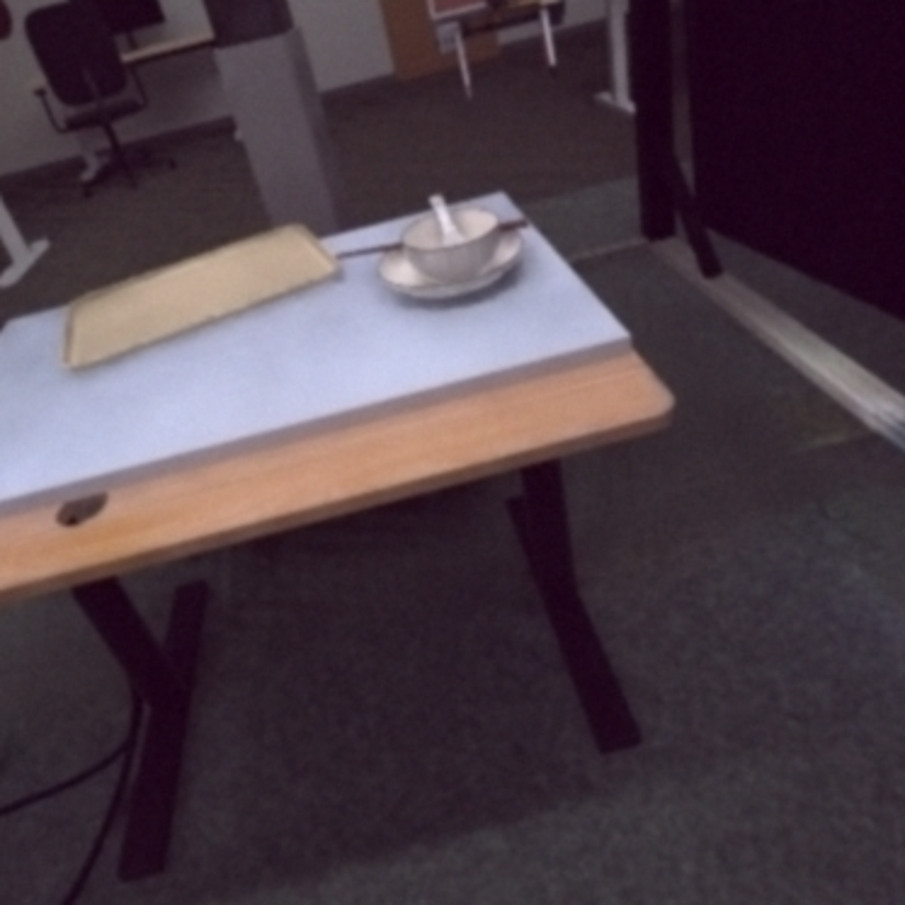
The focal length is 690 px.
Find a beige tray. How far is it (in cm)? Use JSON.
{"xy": [88, 331], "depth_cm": 97.2}
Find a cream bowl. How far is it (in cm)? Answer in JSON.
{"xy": [447, 260], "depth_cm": 76.6}
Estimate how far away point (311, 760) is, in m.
1.016
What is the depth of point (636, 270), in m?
2.074
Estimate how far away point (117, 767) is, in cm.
107.5
